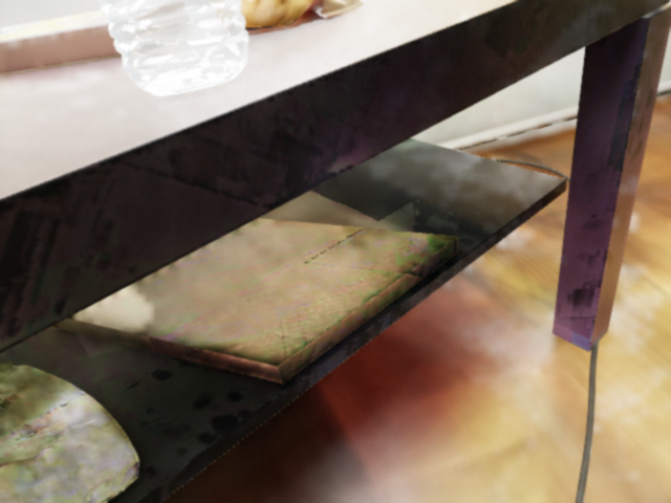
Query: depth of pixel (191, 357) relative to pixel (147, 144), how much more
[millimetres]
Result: Around 237 millimeters.
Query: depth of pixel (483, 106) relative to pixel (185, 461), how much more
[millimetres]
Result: Around 760 millimeters.
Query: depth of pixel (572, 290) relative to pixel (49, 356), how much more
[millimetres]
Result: Around 142 millimeters.
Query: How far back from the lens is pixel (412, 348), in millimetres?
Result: Around 676 millimeters.
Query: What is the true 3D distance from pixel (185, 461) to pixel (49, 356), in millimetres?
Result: Around 203 millimeters.
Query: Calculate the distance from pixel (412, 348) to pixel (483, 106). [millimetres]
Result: Around 666 millimeters.
